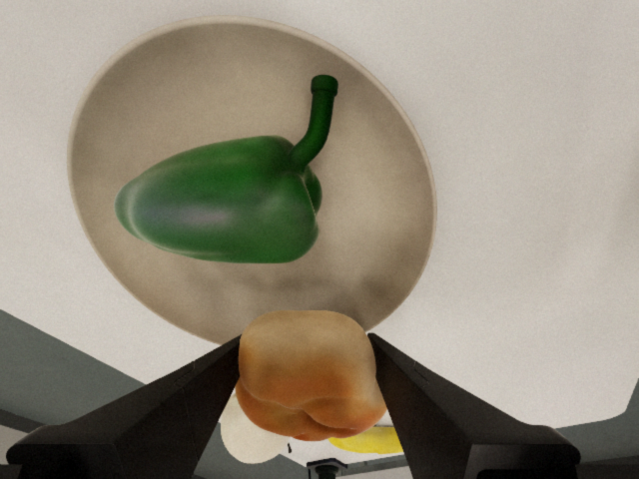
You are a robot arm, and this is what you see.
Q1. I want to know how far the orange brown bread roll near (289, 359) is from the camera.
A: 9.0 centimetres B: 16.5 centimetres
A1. A

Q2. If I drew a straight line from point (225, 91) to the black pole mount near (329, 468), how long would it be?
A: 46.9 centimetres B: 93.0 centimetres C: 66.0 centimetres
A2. C

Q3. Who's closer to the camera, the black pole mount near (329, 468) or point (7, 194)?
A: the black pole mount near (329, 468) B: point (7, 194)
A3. B

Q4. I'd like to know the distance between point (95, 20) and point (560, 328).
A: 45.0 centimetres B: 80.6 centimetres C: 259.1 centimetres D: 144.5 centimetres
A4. A

